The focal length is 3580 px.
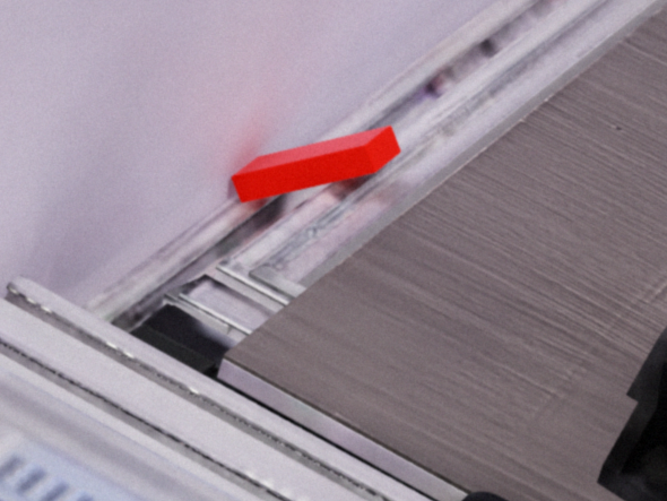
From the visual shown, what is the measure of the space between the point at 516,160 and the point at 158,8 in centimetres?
22.7

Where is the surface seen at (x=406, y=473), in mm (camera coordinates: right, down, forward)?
(29, 88, 1422)

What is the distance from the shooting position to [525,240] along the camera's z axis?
156.3cm

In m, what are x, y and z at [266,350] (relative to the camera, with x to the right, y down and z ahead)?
(-0.027, 0.040, 1.455)

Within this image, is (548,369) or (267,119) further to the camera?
(267,119)

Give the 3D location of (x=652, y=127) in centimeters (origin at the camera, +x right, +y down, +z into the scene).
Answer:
(14.9, -5.7, 166.5)

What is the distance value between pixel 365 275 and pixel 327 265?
40 mm

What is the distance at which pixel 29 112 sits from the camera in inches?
54.84

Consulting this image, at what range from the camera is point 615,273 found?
1.558 m

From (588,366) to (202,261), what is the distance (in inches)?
7.82

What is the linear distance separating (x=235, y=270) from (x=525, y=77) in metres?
0.260

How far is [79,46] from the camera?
1405 millimetres

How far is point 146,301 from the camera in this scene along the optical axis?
1.563m

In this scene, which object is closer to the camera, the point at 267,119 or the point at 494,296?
the point at 494,296

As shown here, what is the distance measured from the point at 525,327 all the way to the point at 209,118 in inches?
6.74

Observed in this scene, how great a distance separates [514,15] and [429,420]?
427 millimetres

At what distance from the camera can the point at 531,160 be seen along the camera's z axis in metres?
1.618

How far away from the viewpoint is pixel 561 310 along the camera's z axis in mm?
1525

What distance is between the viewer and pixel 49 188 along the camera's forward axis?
56.87 inches

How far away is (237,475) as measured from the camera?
1.395m
